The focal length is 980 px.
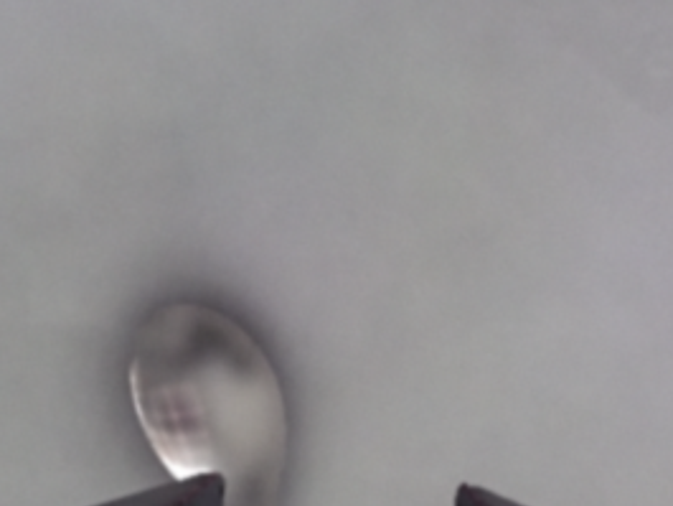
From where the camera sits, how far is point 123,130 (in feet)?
0.597

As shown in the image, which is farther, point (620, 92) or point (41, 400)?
point (620, 92)

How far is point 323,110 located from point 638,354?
9.3 centimetres

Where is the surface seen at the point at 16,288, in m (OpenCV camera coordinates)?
(-0.057, 0.006, 0.174)

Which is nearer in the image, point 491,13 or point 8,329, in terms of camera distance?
point 8,329

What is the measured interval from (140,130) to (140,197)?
0.49 inches

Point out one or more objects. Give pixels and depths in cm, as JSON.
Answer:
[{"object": "silver teaspoon", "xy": [186, 372], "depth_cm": 17.4}]

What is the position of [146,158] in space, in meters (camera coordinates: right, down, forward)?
(-0.036, -0.018, 0.184)

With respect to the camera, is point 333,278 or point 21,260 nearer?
point 21,260

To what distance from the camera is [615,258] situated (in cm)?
22.6

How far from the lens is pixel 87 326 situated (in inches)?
7.06

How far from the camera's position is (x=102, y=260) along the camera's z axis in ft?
0.592

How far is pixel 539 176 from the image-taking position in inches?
8.59

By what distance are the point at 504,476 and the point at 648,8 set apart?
4.42 inches

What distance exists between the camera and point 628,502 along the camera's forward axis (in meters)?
0.227

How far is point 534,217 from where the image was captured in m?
0.218

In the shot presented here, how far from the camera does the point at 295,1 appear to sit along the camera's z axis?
0.196 metres

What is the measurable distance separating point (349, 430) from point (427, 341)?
0.082 feet
